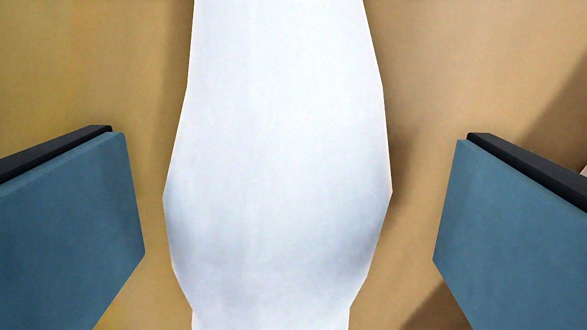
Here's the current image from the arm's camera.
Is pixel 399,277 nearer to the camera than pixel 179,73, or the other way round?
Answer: Pixel 179,73.
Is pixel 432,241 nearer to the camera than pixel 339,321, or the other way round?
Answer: Pixel 339,321.
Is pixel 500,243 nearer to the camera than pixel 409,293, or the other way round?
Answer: Pixel 500,243.
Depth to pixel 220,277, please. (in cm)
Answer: 5.4 centimeters.
